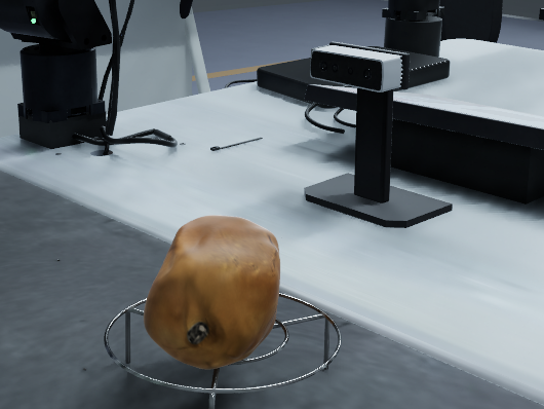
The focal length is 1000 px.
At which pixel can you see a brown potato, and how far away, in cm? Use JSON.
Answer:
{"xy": [190, 296], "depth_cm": 41.2}

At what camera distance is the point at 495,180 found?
73.6 centimetres

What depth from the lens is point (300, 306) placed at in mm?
569

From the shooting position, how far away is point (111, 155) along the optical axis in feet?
2.767

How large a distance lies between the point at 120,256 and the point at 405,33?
641 millimetres

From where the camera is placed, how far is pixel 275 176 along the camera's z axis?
0.788 metres

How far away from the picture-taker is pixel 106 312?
55.4cm

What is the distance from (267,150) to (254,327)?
17.45 inches

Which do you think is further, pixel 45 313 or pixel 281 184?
pixel 281 184

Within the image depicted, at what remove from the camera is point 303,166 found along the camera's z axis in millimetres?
810

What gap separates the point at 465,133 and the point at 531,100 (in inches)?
11.73

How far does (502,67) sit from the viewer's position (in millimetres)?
1150

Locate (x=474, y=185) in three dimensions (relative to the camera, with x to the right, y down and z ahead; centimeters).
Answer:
(15.2, -1.4, 75.0)

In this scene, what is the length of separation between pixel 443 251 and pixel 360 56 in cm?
13.9

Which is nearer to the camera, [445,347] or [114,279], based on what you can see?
[445,347]

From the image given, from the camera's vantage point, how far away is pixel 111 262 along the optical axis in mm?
625

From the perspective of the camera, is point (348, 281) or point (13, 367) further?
point (348, 281)

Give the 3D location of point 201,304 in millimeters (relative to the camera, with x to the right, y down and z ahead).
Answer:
(-29, 41, 409)
